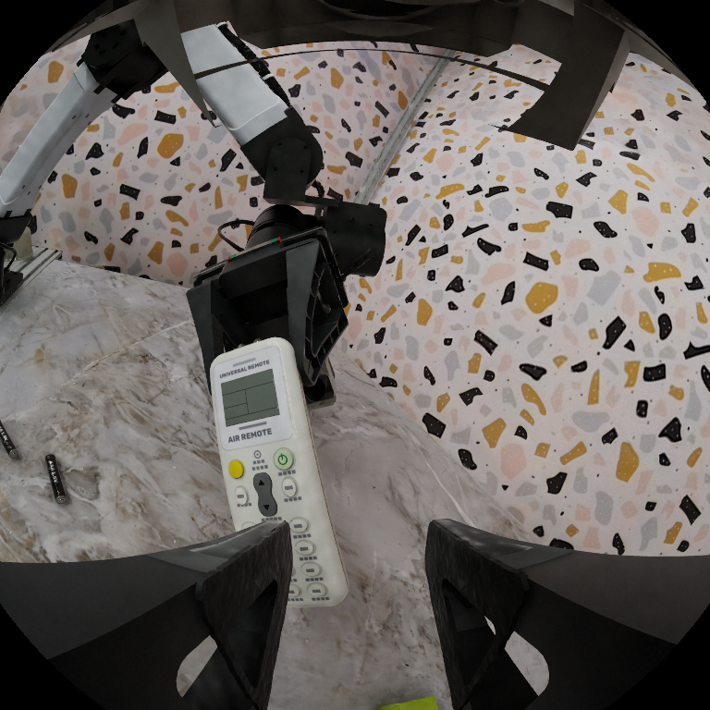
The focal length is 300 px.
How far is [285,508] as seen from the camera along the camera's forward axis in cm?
11.5

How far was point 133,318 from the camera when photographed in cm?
38.8

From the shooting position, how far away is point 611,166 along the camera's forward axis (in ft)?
1.12

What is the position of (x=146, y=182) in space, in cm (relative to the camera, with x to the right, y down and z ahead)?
(-47.1, -39.0, 48.0)

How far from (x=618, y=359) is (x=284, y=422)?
19.79 inches

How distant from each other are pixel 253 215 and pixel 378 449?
634 millimetres

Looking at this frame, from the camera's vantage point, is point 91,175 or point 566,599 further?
point 91,175

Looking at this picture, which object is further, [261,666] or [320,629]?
[320,629]

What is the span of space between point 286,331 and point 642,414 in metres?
0.52

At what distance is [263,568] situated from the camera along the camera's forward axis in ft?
0.16

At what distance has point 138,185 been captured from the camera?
1.545ft

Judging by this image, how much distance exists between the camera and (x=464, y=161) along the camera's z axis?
1.956 ft

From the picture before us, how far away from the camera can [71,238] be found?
16.74 inches

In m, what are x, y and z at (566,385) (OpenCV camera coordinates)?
(0.350, 0.051, 0.408)

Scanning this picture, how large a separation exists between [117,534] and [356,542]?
8.31 inches

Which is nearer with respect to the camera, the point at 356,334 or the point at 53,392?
the point at 53,392

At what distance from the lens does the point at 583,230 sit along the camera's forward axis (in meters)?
0.40

